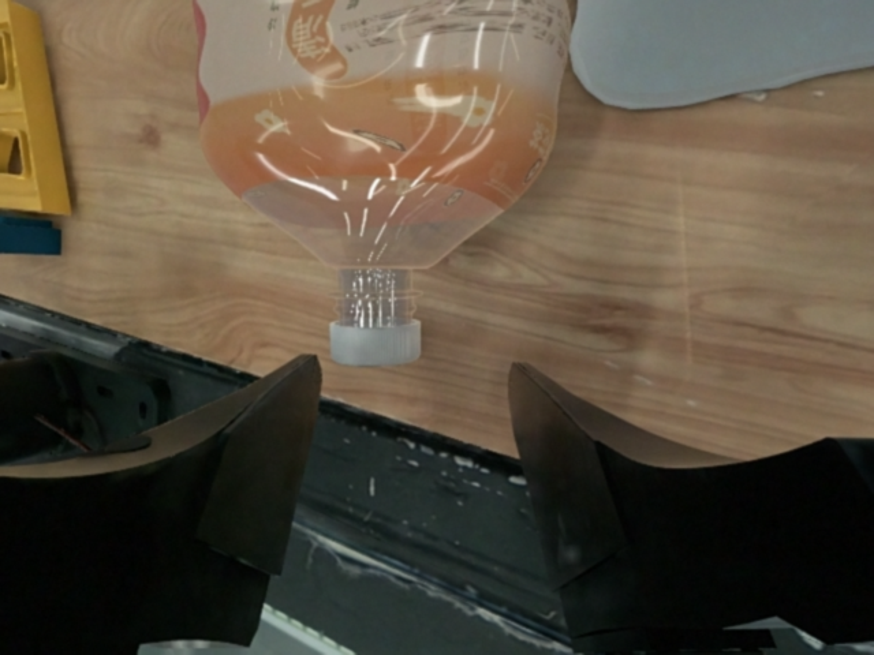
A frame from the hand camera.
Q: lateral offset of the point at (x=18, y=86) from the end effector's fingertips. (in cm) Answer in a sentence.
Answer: Taken left-right from the claw, the point at (x=18, y=86) is located 24.1 cm to the left.
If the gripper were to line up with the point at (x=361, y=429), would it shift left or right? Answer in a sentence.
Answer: To bring the tool in line with the point at (x=361, y=429), nudge it left.
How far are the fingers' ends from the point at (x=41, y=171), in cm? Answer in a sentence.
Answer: From the fingertips, the distance to the point at (x=41, y=171) comes to 27.0 cm.
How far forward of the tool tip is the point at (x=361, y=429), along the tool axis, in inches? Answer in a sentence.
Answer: Along the tool axis, the point at (x=361, y=429) sits beyond the tool tip by 0.2 in.
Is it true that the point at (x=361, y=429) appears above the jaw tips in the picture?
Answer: No.
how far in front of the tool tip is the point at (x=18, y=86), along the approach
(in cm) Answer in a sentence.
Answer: In the pointing direction, the distance still to close between the jaws and the point at (x=18, y=86) is 19.2 cm.
